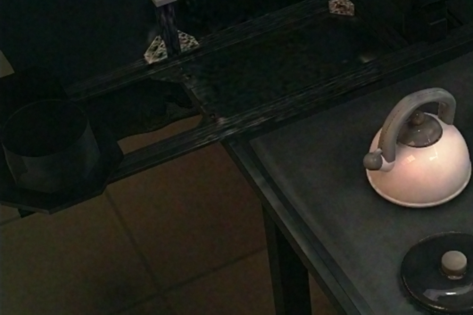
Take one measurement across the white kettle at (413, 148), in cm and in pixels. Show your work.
True size ≈ 13.4 cm
Opposite edges: (400, 99), (429, 206)
Size in the image = √((429 - 400)² + (206 - 99)²) = 111 px
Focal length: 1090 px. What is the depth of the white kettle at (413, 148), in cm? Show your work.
Depth = focal length × true size / size in the image = 1090 × 13.4 / 111 = 131.6 cm
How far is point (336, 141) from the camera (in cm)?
135.6
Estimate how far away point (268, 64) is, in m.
1.471
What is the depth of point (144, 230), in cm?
227.4
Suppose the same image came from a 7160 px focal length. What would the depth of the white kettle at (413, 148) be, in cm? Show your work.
Depth = focal length × true size / size in the image = 7160 × 13.4 / 111 = 864.4 cm
